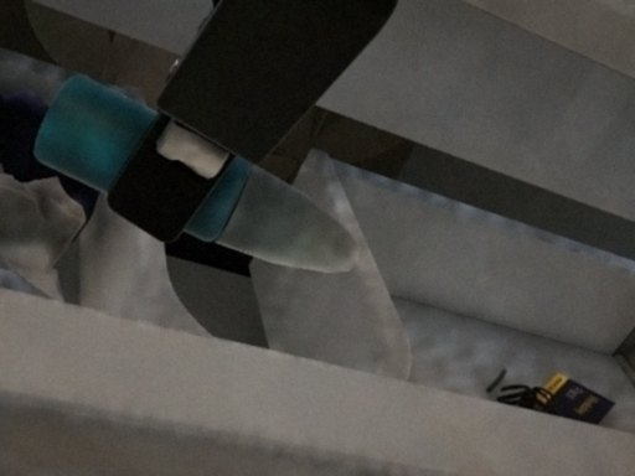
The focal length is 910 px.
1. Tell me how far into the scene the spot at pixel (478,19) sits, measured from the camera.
approx. 438mm
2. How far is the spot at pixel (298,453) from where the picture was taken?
approx. 111mm
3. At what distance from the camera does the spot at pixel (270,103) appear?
approx. 189mm
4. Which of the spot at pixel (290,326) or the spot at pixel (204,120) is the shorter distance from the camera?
the spot at pixel (204,120)
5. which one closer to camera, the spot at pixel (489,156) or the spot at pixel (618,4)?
the spot at pixel (618,4)
